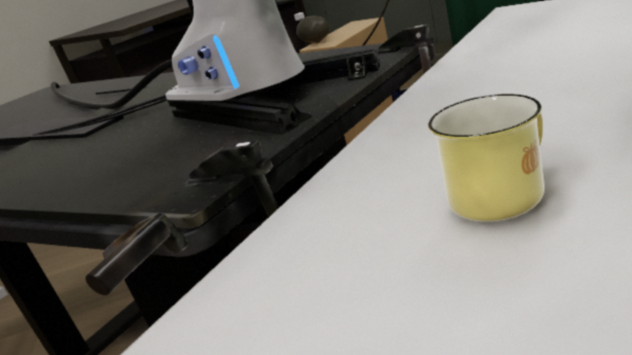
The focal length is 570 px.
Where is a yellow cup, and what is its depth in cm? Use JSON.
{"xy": [477, 189], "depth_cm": 48.8}
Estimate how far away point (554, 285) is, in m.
0.411
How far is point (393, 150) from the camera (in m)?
0.700
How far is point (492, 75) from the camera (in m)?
0.878
